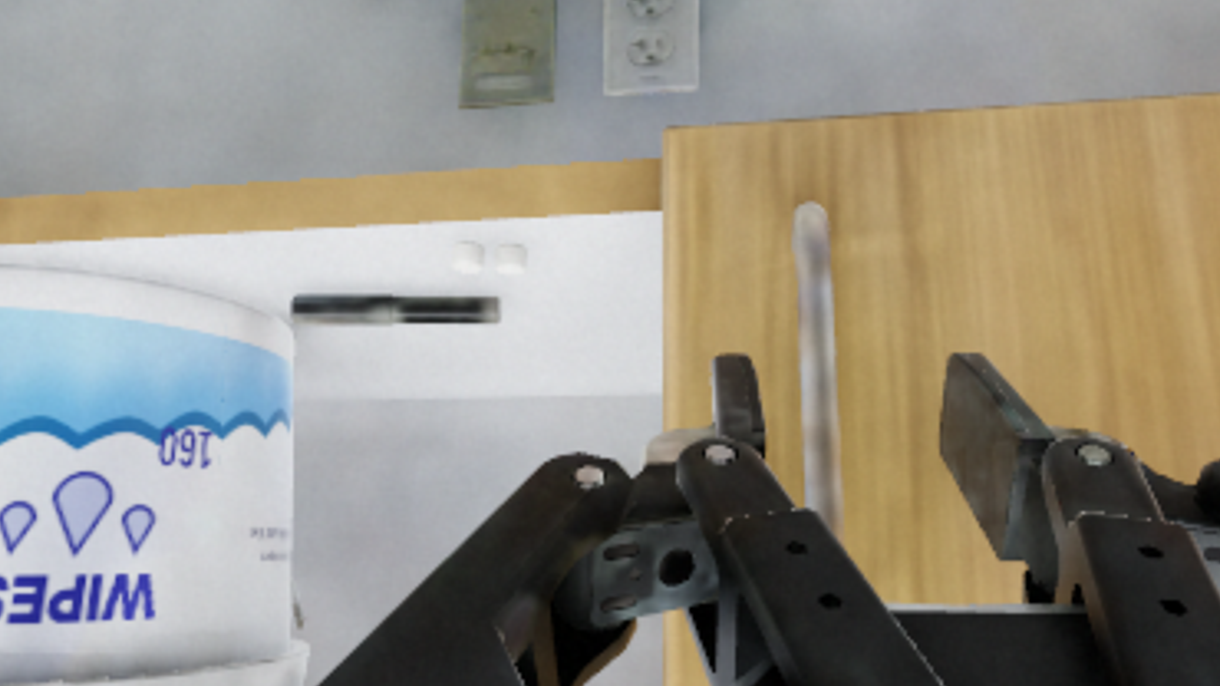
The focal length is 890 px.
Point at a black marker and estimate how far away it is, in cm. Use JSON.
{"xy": [341, 305], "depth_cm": 34.4}
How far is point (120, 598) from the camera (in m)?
0.298
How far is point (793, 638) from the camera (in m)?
0.085
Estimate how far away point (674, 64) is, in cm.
64.0
